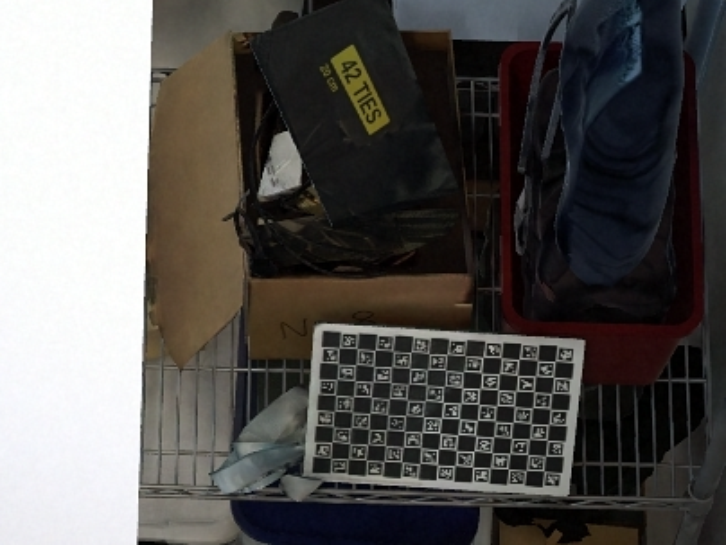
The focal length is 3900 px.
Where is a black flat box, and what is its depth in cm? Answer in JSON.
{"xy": [327, 74], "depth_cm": 432.5}
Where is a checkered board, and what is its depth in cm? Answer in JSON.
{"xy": [362, 421], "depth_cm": 433.8}
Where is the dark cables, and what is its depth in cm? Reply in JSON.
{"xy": [301, 232], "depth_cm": 426.3}
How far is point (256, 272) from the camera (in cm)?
424.2
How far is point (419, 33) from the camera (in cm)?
440.0
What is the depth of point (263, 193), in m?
4.325
